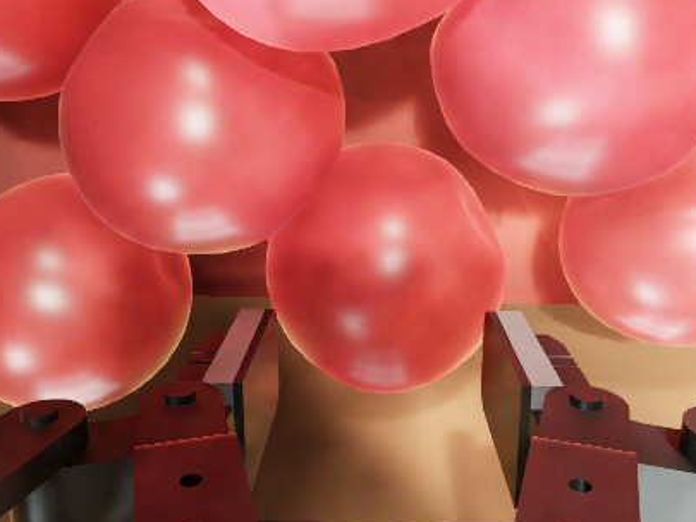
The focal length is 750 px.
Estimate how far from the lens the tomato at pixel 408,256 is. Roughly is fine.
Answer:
17cm.
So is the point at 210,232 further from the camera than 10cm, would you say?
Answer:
Yes.
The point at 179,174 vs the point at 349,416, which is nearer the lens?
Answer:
The point at 179,174.
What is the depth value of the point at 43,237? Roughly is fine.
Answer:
18cm.
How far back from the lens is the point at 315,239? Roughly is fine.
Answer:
18cm.
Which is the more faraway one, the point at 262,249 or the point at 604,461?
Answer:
The point at 262,249.
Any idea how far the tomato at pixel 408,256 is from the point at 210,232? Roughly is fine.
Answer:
5cm.
